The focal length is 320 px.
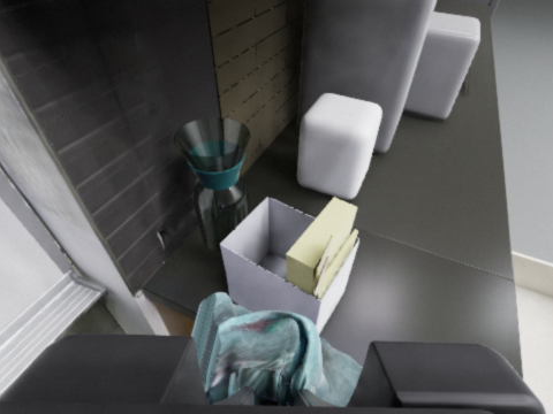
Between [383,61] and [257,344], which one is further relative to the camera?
[383,61]

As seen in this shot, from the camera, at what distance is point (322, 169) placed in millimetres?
689

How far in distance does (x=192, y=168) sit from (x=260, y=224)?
143 millimetres

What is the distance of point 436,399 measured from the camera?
0.038 m

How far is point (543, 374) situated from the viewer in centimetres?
61.7

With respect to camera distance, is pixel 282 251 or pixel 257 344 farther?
pixel 282 251

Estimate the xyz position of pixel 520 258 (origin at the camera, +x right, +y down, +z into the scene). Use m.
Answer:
(0.569, 0.119, 0.707)

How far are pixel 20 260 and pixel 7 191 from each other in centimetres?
11.6

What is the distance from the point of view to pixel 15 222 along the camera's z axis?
48.4 centimetres

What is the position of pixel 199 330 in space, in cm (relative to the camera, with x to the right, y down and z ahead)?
(-4.8, 7.9, 20.7)

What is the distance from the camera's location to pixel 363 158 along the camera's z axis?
63.6 centimetres

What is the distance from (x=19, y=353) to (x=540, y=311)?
104.3cm

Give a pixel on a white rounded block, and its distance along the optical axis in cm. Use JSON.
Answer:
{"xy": [348, 153], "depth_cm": 63.3}

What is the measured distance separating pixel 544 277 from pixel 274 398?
0.868 m

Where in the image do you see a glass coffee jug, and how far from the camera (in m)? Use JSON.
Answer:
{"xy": [226, 207], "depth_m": 0.543}

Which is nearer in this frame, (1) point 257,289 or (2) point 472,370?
(2) point 472,370

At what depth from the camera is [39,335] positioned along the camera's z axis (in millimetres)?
538

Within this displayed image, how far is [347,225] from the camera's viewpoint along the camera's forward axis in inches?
16.36

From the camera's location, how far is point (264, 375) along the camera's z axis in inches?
5.03
